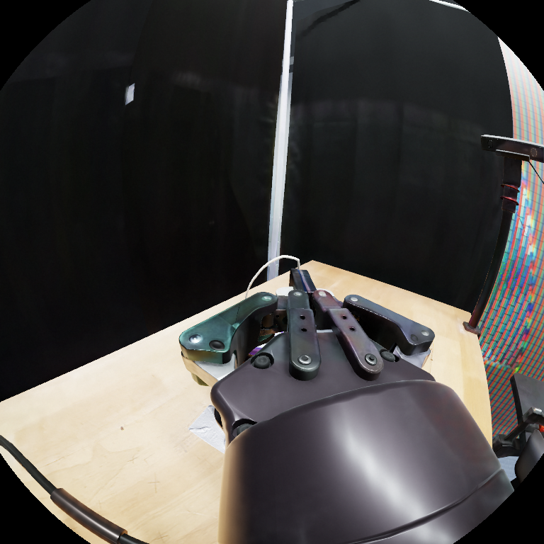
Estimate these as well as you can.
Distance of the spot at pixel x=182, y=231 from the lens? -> approximately 64.4 centimetres
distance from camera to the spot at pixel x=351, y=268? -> approximately 79.2 centimetres
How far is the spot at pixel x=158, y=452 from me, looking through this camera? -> approximately 17.3 centimetres
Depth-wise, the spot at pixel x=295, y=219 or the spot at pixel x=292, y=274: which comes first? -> the spot at pixel x=292, y=274
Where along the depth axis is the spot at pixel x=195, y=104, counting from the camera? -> approximately 51.2 centimetres
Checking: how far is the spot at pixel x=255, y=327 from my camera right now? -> approximately 10.9 centimetres
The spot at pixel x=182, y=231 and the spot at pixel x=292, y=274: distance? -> approximately 57.7 centimetres
